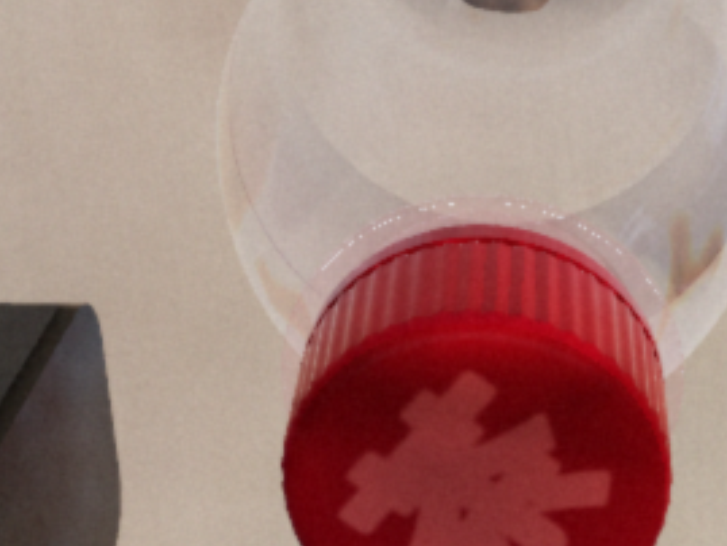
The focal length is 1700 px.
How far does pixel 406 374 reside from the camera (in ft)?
0.393

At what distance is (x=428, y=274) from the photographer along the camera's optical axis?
0.411ft

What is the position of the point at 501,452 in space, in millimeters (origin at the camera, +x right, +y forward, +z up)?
(10, 122, -13)

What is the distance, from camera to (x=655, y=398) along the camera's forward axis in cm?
12.3

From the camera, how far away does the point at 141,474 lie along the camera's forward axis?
1.338 feet

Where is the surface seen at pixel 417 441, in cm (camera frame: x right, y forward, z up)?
(0.4, 12.2, -1.2)

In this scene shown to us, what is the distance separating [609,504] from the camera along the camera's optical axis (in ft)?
0.403

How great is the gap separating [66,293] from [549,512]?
0.277 m

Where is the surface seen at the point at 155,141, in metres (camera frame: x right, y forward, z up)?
(-0.044, 0.371, 0.028)

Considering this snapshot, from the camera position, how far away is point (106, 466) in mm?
135

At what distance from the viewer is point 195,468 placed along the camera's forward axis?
0.406 meters

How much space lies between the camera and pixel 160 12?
0.358 m

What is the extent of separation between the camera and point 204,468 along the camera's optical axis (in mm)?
406

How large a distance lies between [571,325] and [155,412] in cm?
28.9
